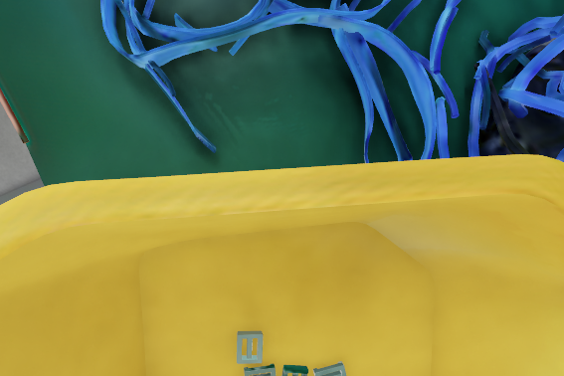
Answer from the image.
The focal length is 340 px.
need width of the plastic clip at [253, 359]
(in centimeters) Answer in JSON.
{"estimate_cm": 1.6}
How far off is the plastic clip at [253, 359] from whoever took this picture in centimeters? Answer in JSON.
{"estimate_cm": 21.4}
